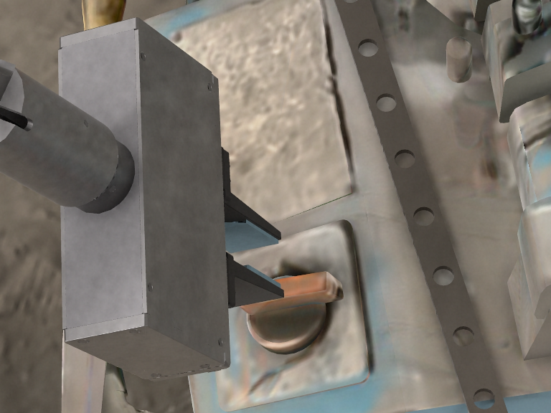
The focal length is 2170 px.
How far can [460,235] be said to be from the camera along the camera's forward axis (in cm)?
116.7

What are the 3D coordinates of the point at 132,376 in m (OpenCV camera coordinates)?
(-0.136, 0.161, 2.062)

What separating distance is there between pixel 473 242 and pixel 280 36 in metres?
0.172

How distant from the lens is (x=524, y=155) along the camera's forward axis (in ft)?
3.543

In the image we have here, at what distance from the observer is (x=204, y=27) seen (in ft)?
4.144

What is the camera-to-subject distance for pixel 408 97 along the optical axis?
1203mm

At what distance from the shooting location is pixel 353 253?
1169mm

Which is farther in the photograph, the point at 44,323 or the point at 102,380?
the point at 44,323

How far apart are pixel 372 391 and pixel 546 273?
135 millimetres

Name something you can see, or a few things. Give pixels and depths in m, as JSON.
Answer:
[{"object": "dark perforated flat bar", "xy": [399, 138], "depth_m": 1.189}]

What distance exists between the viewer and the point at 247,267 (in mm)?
1095

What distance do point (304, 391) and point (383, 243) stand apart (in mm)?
90

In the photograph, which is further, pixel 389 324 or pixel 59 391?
pixel 59 391

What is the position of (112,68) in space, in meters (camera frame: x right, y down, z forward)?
(-0.076, -0.065, 1.015)

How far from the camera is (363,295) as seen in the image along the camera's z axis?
1160 millimetres

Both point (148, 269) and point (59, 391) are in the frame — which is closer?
point (148, 269)

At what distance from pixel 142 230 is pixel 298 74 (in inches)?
10.52

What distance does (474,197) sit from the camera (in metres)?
1.176
